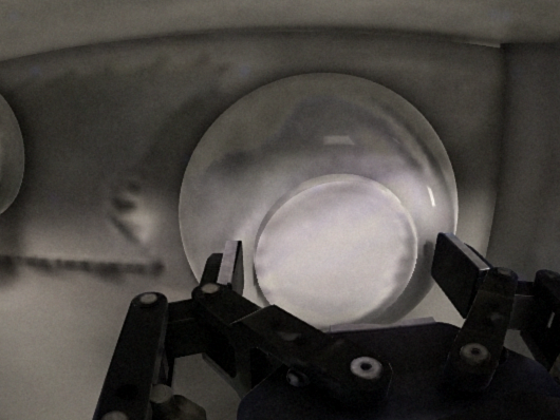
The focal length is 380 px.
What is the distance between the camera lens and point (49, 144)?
185 millimetres

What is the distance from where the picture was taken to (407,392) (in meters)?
0.07

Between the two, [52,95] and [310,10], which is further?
[52,95]

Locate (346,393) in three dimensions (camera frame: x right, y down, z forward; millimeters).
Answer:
(14, 36, 68)

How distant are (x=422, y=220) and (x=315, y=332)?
9.9 cm

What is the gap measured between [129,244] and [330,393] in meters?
0.17

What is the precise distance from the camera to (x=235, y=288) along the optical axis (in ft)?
0.43

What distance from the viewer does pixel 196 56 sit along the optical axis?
175 mm

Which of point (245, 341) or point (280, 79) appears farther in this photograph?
point (280, 79)

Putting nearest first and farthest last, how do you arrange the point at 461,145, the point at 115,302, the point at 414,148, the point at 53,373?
1. the point at 414,148
2. the point at 461,145
3. the point at 115,302
4. the point at 53,373

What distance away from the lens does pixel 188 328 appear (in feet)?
0.35

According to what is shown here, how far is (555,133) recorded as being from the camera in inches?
6.24

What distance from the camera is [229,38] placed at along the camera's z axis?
0.17 meters

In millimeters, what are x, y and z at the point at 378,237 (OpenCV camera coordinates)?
(43, 12, 159)

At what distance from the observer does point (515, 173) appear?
0.19 m

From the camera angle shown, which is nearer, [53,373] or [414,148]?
[414,148]

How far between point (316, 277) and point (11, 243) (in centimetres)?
19.9

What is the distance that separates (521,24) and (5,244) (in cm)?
31.3

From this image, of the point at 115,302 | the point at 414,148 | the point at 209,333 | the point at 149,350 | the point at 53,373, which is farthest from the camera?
the point at 53,373

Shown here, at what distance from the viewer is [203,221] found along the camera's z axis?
0.559 feet

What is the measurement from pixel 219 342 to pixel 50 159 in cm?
15.4

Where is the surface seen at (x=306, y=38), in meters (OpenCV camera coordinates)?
(0.015, -0.085, 0.174)

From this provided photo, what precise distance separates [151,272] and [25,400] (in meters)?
0.21
